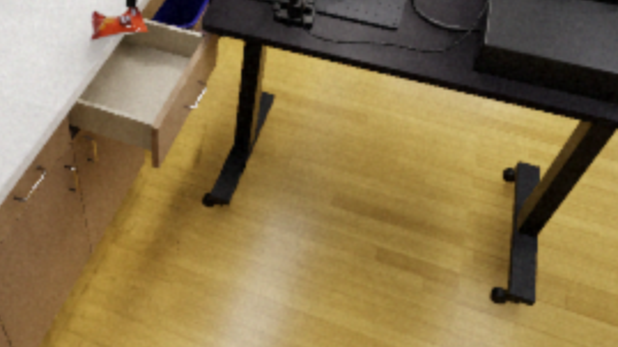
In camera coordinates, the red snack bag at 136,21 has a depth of one hundred fifty-one centimetres.
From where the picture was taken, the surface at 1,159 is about one hundred thirty-one centimetres away.
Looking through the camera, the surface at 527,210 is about two hundred thirty-seven centimetres away.
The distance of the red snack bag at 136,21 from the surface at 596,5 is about one hundred thirteen centimetres.
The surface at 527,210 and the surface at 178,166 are one hundred twenty-one centimetres apart.
